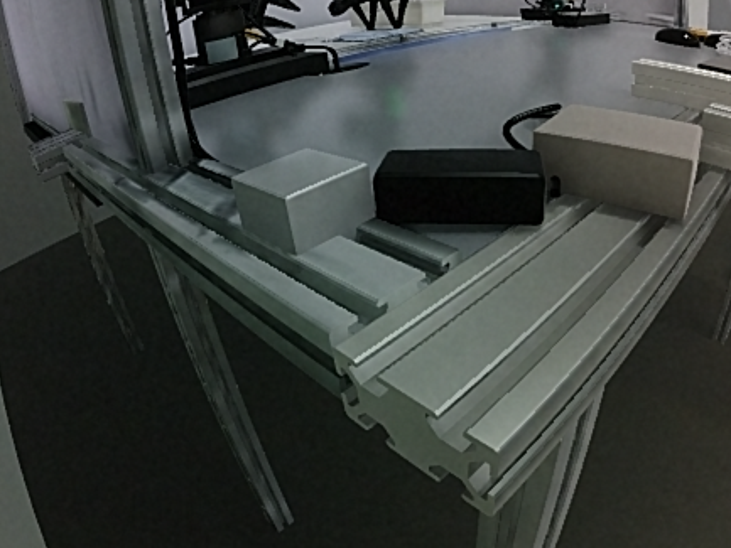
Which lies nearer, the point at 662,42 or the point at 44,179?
the point at 44,179

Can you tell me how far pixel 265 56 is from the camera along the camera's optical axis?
567 mm

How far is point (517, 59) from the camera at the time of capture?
0.540 m

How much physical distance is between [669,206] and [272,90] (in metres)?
0.431

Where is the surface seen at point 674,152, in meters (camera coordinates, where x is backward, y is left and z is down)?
(-0.175, -0.123, -0.049)

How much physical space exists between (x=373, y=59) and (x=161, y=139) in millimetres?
393

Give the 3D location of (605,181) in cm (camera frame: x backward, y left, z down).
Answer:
(-19.8, -10.1, -4.0)

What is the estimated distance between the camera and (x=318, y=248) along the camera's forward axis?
0.616 feet

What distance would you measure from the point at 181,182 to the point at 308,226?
129 mm

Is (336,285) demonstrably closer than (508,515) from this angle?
Yes

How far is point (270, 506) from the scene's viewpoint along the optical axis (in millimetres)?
842

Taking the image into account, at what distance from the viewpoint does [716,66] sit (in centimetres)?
45.3

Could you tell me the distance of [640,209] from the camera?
7.63 inches

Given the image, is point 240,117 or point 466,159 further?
point 240,117

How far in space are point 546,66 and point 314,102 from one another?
0.256 metres

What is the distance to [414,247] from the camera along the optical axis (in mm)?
180

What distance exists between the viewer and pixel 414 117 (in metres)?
0.349
